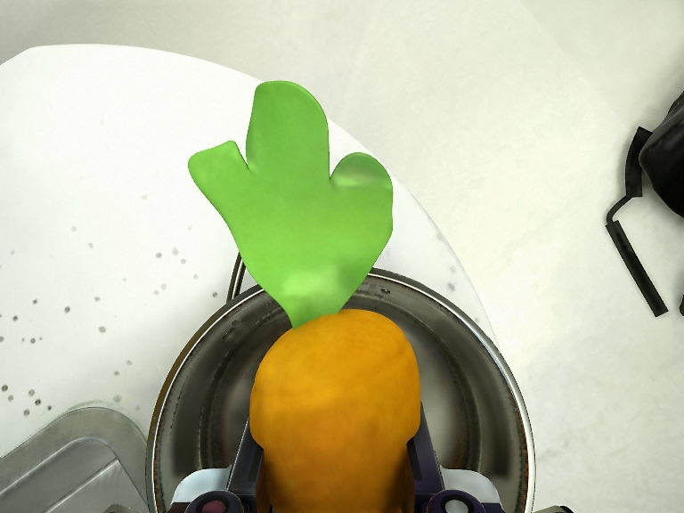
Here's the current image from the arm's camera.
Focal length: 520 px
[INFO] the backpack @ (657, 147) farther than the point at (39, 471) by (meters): 0.546
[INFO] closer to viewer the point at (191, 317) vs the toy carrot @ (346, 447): toy carrot @ (346, 447)
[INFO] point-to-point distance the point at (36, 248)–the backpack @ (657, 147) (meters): 0.829
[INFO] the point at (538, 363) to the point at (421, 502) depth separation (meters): 0.685
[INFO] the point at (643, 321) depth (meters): 0.814
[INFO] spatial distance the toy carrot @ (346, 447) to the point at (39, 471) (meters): 0.180
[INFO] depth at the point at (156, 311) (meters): 0.242
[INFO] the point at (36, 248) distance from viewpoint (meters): 0.247
